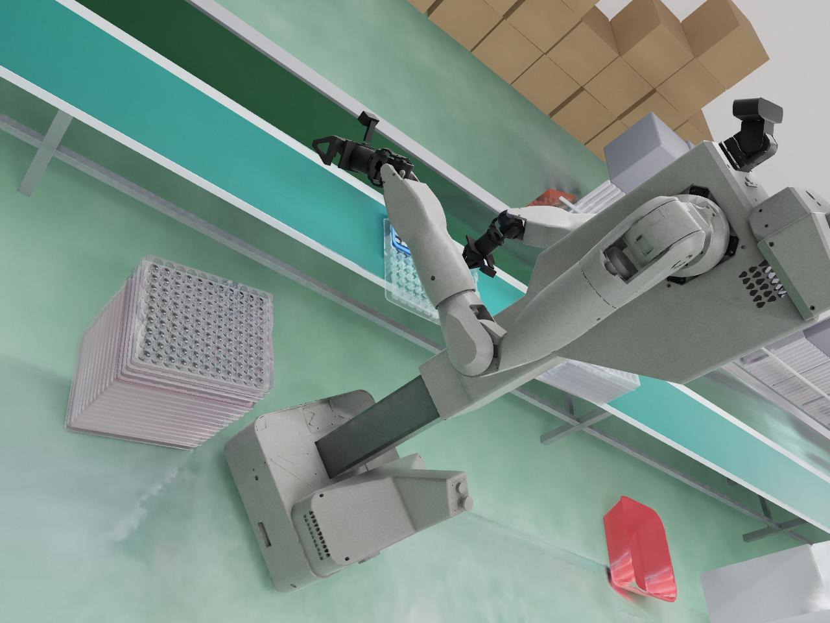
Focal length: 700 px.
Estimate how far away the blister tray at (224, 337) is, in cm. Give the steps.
Real size ≈ 37.2 cm
Opposite edges: (134, 307), (271, 338)
Size in the image = √((271 - 134)² + (338 - 307)²) = 140 px
Distance = focal length × real size / size in the image = 700 × 37.2 / 140 = 186.0 cm
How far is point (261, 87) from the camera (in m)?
2.098
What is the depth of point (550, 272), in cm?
154.0
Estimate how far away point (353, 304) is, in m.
2.598
